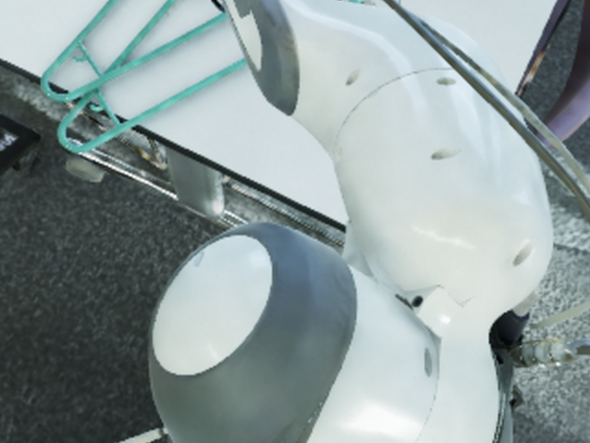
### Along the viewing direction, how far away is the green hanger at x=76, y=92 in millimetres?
959

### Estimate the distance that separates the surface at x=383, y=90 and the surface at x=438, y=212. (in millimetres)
88

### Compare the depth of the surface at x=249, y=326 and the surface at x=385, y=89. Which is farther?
surface at x=385, y=89

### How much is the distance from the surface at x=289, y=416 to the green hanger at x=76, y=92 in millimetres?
682

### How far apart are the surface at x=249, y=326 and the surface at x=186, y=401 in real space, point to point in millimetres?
42

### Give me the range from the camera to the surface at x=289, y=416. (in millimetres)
357

